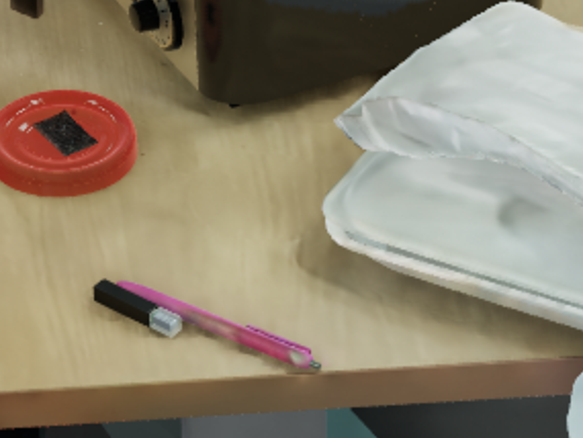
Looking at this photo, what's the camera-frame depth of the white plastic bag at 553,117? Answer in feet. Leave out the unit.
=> 8.2
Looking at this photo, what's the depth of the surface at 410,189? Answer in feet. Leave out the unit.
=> 8.3
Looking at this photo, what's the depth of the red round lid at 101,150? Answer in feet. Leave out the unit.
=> 8.6
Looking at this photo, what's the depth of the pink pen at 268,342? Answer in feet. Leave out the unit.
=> 8.1
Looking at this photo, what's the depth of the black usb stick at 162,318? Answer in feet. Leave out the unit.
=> 8.2
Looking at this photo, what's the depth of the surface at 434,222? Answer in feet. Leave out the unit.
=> 8.2
